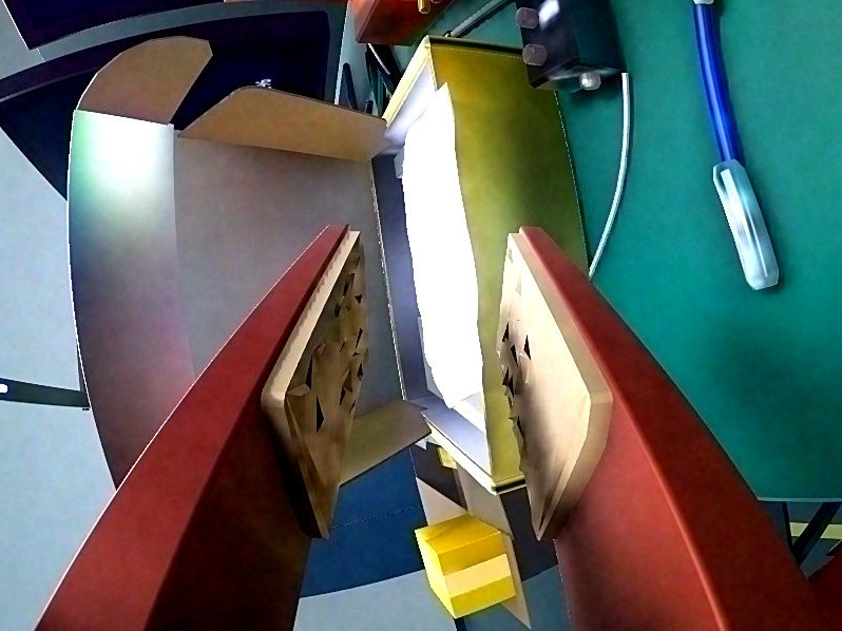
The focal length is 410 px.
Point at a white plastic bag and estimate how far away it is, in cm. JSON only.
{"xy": [435, 204], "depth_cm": 18.5}
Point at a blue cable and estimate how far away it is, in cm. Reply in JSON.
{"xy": [746, 235], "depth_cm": 9.5}
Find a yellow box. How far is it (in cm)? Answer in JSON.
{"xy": [457, 536], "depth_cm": 87.8}
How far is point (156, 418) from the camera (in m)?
0.165
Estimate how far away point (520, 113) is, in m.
0.179
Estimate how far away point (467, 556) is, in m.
0.804
